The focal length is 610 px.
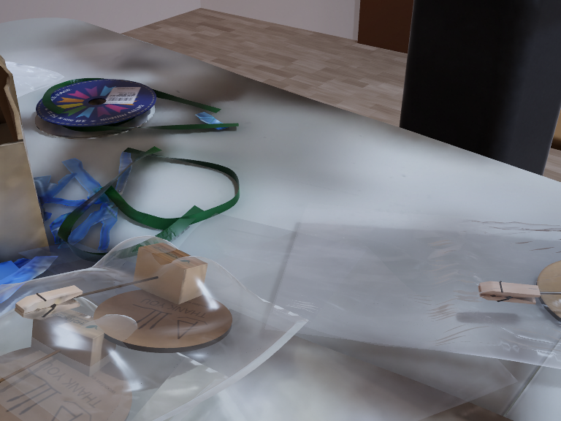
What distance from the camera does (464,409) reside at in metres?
0.323

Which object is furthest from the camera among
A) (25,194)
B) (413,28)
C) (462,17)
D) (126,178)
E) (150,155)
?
(413,28)

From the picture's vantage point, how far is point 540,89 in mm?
736

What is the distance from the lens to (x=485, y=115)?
2.423ft

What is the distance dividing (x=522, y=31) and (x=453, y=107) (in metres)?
0.130

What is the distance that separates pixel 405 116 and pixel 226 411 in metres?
0.619

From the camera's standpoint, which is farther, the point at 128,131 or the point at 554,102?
the point at 554,102

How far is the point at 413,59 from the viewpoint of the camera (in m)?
0.810

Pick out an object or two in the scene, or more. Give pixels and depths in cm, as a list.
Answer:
- green ribbon spool (112, 108): 62.9 cm
- blue film strip (55, 223): 47.4 cm
- clear bag (364, 256): 41.4 cm

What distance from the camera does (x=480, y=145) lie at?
0.759m

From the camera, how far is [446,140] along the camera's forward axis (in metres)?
0.803

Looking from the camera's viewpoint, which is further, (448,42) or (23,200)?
(448,42)

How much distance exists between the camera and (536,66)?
709 millimetres

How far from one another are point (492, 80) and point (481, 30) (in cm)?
5.9

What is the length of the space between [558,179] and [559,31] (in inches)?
54.23

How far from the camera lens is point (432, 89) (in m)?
0.797

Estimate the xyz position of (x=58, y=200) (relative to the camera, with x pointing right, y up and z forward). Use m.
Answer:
(-0.182, 0.008, 0.503)

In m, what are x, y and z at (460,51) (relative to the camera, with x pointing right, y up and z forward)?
(0.217, 0.191, 0.739)
